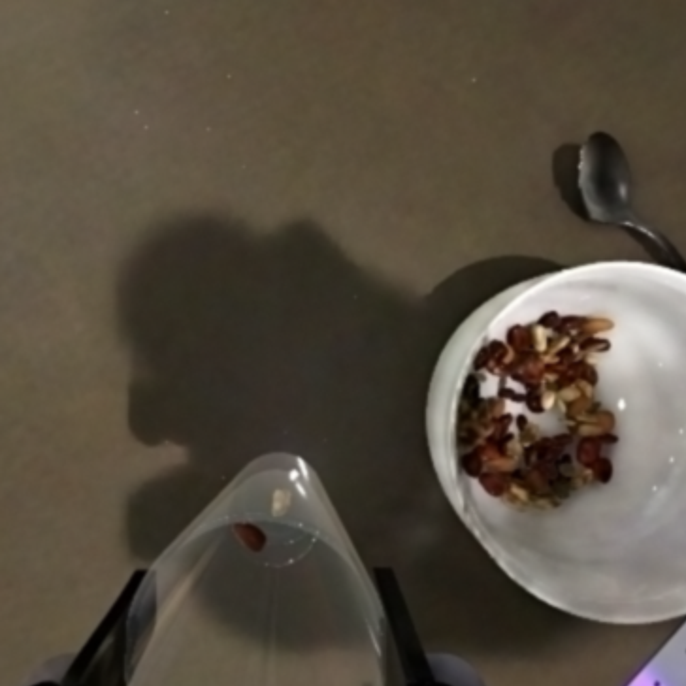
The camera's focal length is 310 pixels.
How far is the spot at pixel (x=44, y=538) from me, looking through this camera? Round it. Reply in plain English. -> Roughly 18 cm from the viewpoint.
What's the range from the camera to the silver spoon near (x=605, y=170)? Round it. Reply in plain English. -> 23 cm from the camera.
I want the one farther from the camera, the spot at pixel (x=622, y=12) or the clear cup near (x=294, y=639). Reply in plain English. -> Probably the spot at pixel (x=622, y=12).
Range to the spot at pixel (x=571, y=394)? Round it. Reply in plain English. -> It's 22 cm away.
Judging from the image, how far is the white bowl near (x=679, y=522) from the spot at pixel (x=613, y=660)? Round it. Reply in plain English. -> 13 cm or so.
